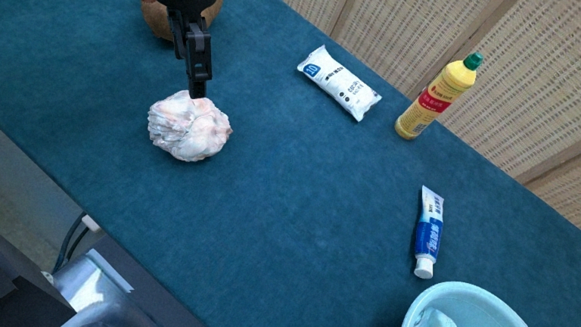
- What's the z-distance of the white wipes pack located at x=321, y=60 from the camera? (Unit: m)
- That's 0.760 metres.
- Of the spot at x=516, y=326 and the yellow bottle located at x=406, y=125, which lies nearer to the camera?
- The spot at x=516, y=326 is nearer.
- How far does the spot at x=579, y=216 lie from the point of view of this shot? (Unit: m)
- It's roughly 1.143 metres from the lens.
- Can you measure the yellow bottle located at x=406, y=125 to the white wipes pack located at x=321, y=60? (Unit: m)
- Close to 0.249 metres.
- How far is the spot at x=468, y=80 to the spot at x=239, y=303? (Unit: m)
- Approximately 0.564 metres.
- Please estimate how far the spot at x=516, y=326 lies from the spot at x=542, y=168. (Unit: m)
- It comes to 0.804 metres.
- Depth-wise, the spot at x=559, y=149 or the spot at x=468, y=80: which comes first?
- It looks like the spot at x=468, y=80 is nearer.
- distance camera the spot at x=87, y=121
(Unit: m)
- Depth: 0.533 metres.
